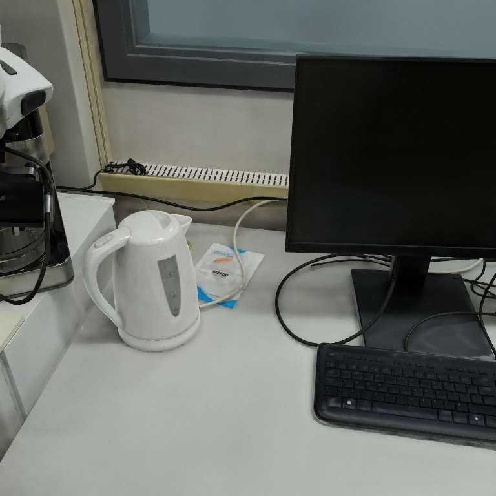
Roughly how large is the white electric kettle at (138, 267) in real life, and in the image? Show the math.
Physical size ~ 23.1 cm
Endpoints: (134, 213), (144, 340)
Size in pixels = sqrt((144 - 134)**2 + (340 - 213)**2) = 127 px
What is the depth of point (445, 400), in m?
0.846
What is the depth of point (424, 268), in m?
1.035
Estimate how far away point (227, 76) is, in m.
1.115
